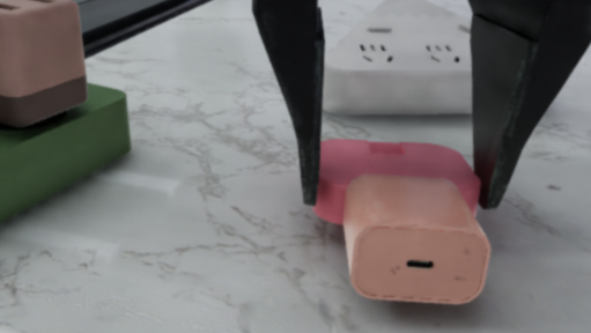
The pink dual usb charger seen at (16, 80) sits 244 mm from the camera.
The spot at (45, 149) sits 262 mm from the camera.
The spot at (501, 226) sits 267 mm from the camera.
